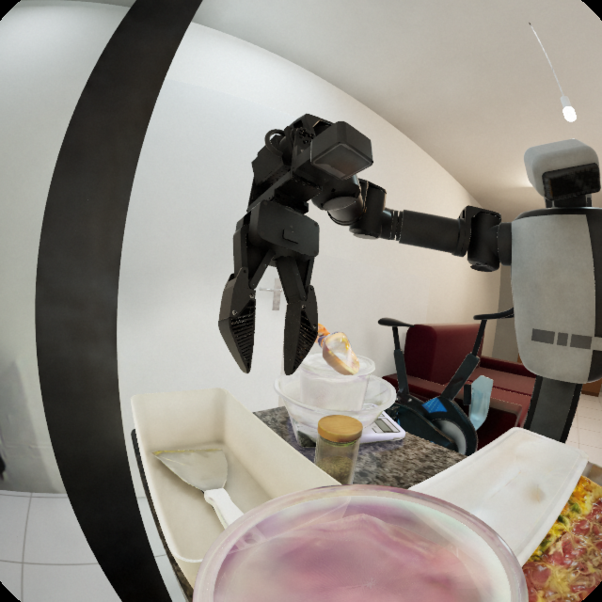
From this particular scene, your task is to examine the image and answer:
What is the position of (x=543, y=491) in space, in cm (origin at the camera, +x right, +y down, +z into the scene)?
(31.5, 24.8, 21.1)

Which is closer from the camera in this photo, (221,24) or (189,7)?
(189,7)

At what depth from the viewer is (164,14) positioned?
30.0 cm

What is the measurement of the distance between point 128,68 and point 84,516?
79.9 cm

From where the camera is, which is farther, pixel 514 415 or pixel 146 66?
pixel 514 415

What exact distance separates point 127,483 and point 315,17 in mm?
2033

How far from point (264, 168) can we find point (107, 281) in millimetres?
274

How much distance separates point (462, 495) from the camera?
25.1 centimetres

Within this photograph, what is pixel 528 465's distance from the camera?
0.909 ft

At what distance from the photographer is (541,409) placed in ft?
1.751

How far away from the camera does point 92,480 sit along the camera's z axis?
1.065ft

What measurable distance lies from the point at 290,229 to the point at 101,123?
357mm

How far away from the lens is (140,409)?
1.240 feet

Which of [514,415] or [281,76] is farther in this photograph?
[281,76]

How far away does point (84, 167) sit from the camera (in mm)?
299

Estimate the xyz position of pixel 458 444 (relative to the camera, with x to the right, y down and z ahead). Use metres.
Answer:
(0.927, 0.844, 1.343)

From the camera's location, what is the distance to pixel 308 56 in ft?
4.464
